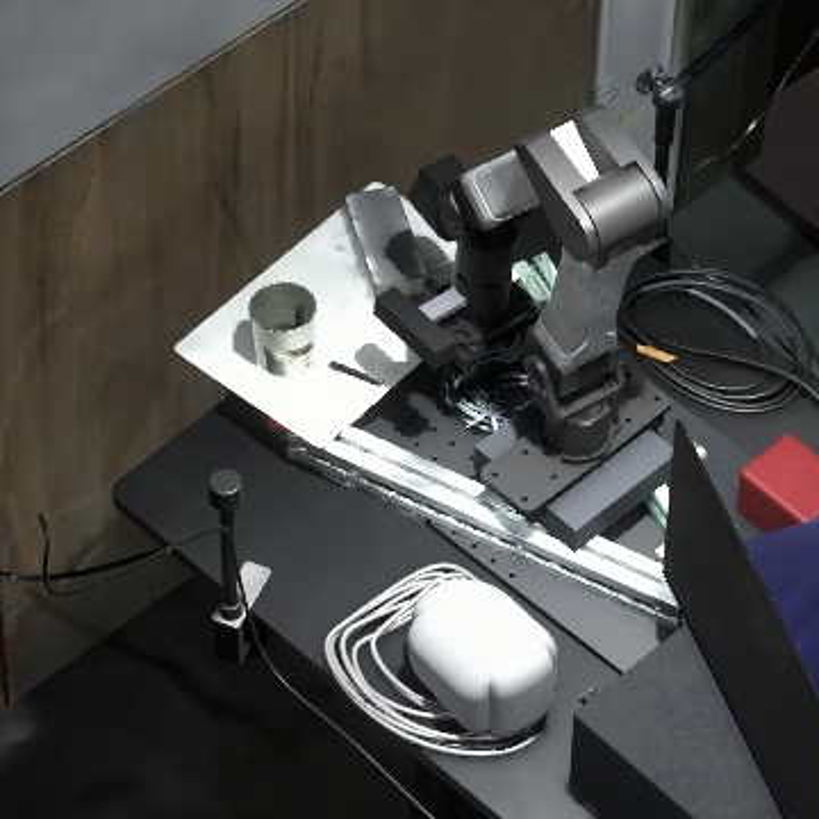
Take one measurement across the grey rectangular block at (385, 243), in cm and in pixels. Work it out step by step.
Real span: about 5.8 cm
Endpoints: (359, 252), (413, 234)
Apparent span = sqrt((413 - 359)^2 + (252 - 234)^2) = 57 px
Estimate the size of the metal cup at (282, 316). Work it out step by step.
Real span: about 9.3 cm
Endpoints: (282, 282), (282, 377)
Apparent span = 377 - 282 = 95 px
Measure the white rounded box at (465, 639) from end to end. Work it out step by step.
Real span: about 16.3 cm
Endpoints: (422, 596), (543, 717)
Apparent span = sqrt((543 - 422)^2 + (717 - 596)^2) = 171 px
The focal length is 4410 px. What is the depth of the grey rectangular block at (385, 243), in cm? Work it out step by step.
Distance from the camera = focal length * real span / apparent span = 4410 * 5.8 / 57 = 448.7 cm
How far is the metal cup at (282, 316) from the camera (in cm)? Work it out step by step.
Distance from the camera = focal length * real span / apparent span = 4410 * 9.3 / 95 = 431.7 cm
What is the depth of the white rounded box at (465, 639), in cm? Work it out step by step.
Distance from the camera = focal length * real span / apparent span = 4410 * 16.3 / 171 = 420.4 cm
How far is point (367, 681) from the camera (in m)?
4.203
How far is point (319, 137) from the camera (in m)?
4.943
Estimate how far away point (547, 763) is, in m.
4.159
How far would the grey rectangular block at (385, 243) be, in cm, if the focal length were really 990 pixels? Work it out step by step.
Distance from the camera = focal length * real span / apparent span = 990 * 5.8 / 57 = 100.7 cm
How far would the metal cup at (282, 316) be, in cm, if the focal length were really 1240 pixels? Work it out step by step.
Distance from the camera = focal length * real span / apparent span = 1240 * 9.3 / 95 = 121.4 cm
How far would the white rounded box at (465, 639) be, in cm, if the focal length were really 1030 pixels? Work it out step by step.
Distance from the camera = focal length * real span / apparent span = 1030 * 16.3 / 171 = 98.2 cm
